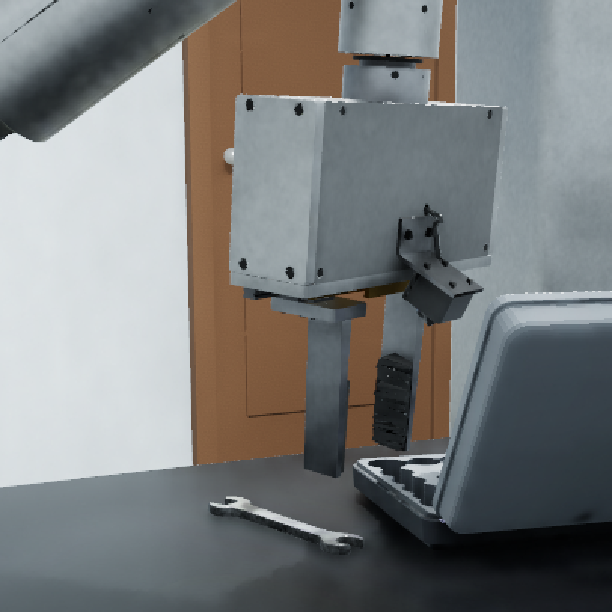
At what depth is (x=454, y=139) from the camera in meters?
0.583

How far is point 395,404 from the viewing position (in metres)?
0.616

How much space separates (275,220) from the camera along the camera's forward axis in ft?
1.679

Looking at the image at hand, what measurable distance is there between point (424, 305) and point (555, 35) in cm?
43.2

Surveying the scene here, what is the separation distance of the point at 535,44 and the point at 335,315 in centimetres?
46.9

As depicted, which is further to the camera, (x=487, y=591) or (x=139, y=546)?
(x=139, y=546)

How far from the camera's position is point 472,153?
1.964 ft

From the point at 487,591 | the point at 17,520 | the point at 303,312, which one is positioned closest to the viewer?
the point at 487,591

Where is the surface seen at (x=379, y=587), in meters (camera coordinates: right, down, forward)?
(0.032, 0.123, 0.508)

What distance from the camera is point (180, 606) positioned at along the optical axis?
48.5 centimetres

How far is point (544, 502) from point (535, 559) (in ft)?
0.108

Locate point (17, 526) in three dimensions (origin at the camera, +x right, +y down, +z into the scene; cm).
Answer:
(-15.0, 11.4, 60.7)

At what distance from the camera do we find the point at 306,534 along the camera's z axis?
578 mm

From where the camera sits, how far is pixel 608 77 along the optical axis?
930 mm

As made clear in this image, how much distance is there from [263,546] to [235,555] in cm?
1.9

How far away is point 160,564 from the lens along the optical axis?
1.778 ft

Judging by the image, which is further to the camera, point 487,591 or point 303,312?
point 303,312
